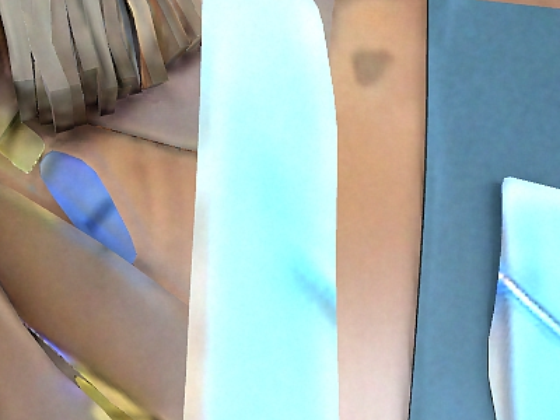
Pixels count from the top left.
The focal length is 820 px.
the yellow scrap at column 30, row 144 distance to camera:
26.8 cm
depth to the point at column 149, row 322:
24.9 cm
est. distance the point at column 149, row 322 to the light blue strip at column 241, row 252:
10.1 cm
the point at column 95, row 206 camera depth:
26.1 cm
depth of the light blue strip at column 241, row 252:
15.7 cm
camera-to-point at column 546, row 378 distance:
25.0 cm
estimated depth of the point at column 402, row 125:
28.1 cm
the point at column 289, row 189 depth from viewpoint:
16.2 cm
